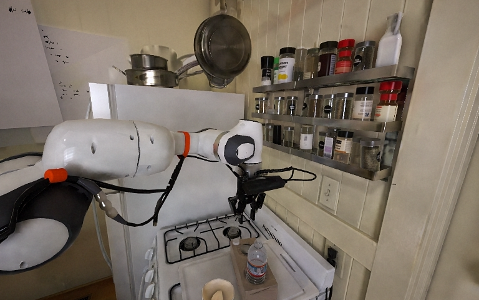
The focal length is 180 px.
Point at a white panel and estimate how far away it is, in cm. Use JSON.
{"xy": [120, 240], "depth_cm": 93.9}
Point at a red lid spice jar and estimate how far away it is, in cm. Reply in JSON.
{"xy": [346, 60], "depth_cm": 53.0}
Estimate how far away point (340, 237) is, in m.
0.647
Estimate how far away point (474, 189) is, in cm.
45.2
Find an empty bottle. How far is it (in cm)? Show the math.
Pixel: (257, 250)
Edge pixels: (256, 283), (257, 239)
Apparent span = √((257 − 256)² + (283 − 239)²) = 44 px
Real span ≈ 13.3 cm
Distance = focal length × real span / apparent span = 180 × 13.3 / 44 = 54.4 cm
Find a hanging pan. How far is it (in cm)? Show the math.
Pixel: (229, 36)
Edge pixels: (198, 62), (245, 26)
Apparent span = √((245 − 198)² + (62 − 26)²) = 59 px
Real span ≈ 24.0 cm
Distance = focal length × real span / apparent span = 180 × 24.0 / 59 = 73.2 cm
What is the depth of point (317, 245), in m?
0.764
